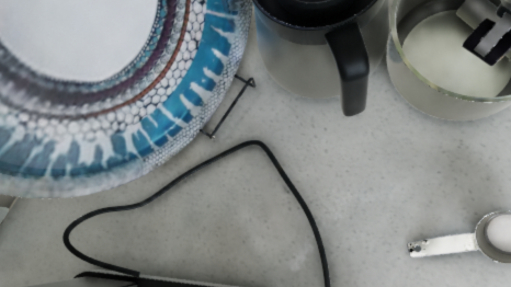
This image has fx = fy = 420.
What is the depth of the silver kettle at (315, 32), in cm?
45.2
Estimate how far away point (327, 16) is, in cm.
39.3
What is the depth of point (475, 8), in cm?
47.7
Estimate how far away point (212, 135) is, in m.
0.525
